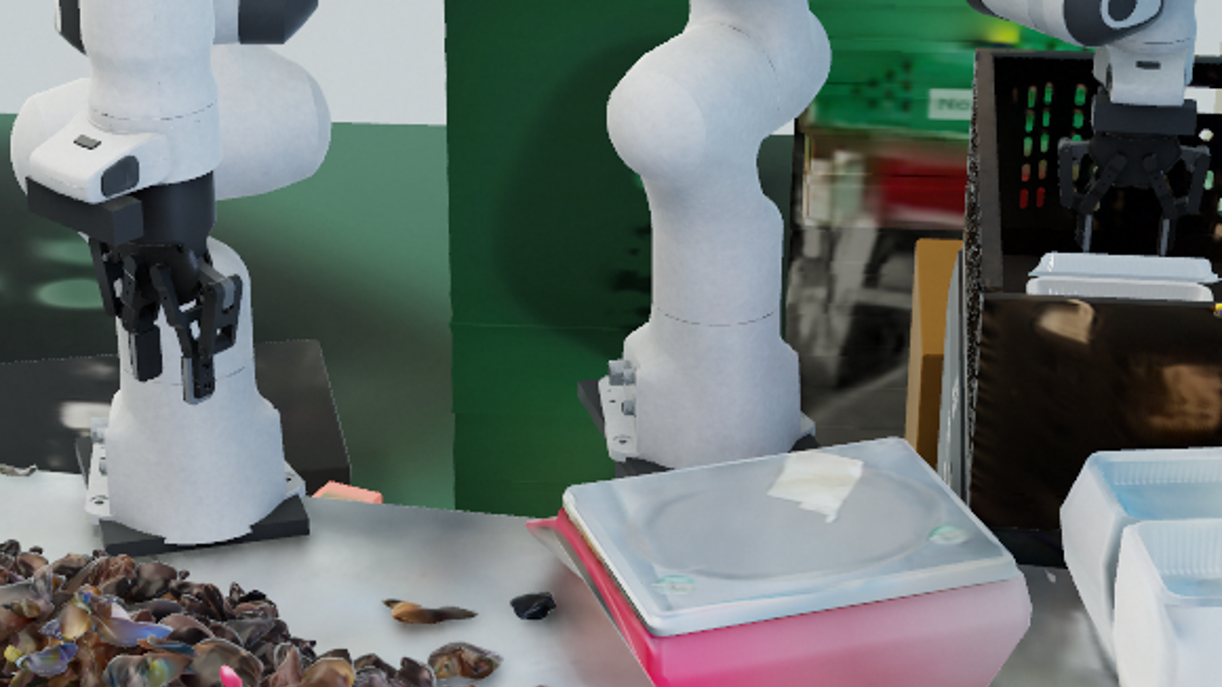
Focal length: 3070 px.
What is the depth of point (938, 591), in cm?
230.4
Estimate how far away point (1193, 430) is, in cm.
251.3
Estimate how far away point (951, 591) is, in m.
2.31
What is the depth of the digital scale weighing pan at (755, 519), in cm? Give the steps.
Physical size ≈ 29.4 cm
Edges: (602, 563), (966, 507)
Apparent size = √((966 − 602)² + (563 − 507)²) = 368 px
Depth = focal length × physical size ÷ apparent size = 3070 × 29.4 ÷ 368 = 245.3 cm
